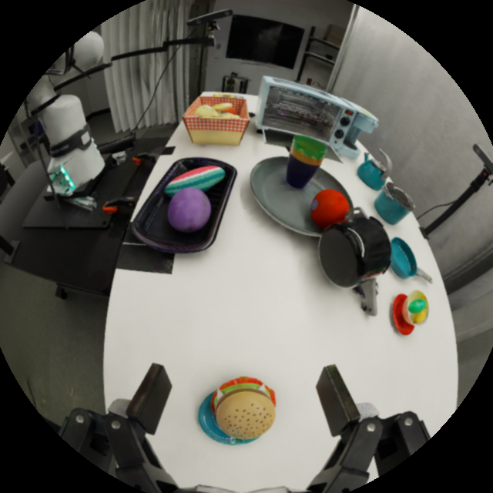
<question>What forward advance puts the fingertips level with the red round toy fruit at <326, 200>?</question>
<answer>0.252 meters</answer>
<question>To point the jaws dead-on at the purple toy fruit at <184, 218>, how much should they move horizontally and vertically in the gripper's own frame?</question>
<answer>left by 0.092 meters, up by 0.071 meters</answer>
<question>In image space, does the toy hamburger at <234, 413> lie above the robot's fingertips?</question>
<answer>no</answer>
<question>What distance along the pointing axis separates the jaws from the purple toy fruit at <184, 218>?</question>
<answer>0.194 meters</answer>
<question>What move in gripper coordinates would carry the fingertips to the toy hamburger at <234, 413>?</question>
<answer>left by 0.010 meters, down by 0.101 meters, forward by 0.014 meters</answer>
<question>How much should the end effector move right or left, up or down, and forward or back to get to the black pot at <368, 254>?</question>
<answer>right by 0.173 meters, up by 0.029 meters, forward by 0.136 meters</answer>
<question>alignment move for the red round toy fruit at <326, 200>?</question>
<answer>right by 0.153 meters, up by 0.102 meters</answer>
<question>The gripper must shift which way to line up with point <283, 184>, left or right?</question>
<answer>right</answer>
